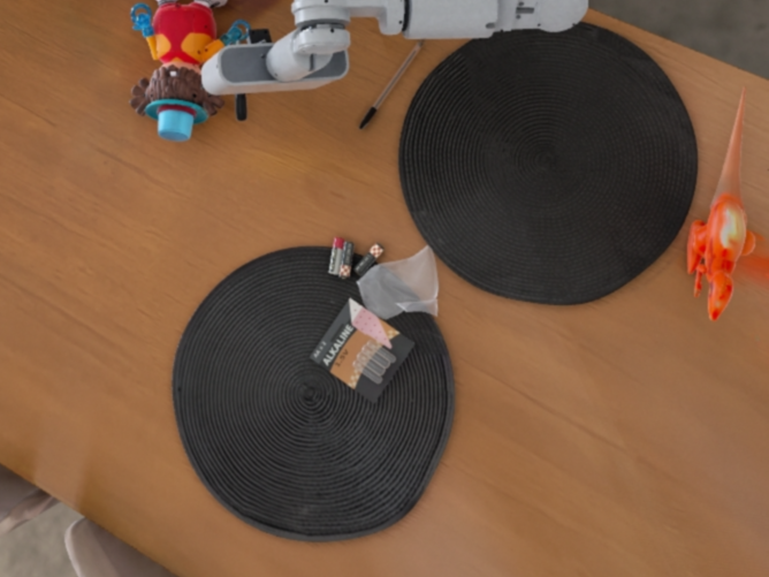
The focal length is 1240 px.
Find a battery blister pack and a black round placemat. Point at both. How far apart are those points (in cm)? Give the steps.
Battery blister pack: at (350, 349), depth ≈ 167.5 cm
Black round placemat: at (297, 426), depth ≈ 167.3 cm
Gap across the image ≈ 12.6 cm
Depth gap = 167.5 − 167.3 = 0.2 cm
Total distance = √(gap across the image² + depth gap²) = √(12.6² + 0.2²) = 12.6 cm
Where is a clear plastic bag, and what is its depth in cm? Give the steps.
Pixel: (382, 291)
Edge pixels: (363, 303), (437, 279)
Apparent size = √((437 − 363)² + (303 − 279)²) = 78 px
Actual size ≈ 10.5 cm
Distance from the camera = focal length × actual size / apparent size = 1240 × 10.5 / 78 = 166.9 cm
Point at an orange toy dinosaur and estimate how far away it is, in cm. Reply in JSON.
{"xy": [730, 241], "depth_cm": 149.9}
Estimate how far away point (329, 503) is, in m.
1.648
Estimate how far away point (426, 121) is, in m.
1.712
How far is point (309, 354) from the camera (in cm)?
168.7
